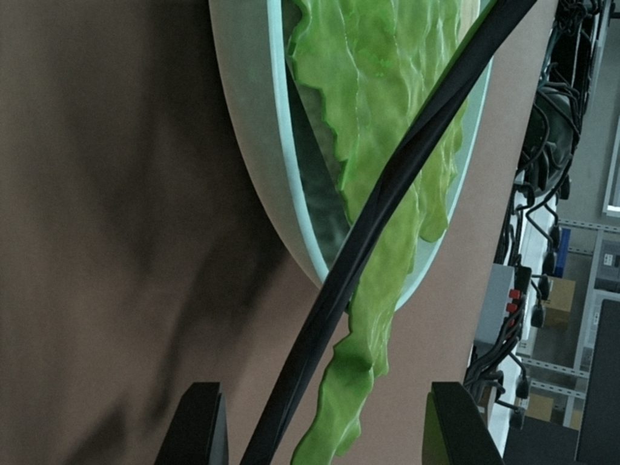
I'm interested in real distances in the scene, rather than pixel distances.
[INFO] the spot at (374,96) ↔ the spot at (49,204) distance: 0.071 m
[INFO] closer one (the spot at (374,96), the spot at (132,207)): the spot at (132,207)
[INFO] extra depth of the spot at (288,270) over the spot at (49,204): 0.090 m
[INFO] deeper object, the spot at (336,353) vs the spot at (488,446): the spot at (336,353)
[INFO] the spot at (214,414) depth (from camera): 0.120 m
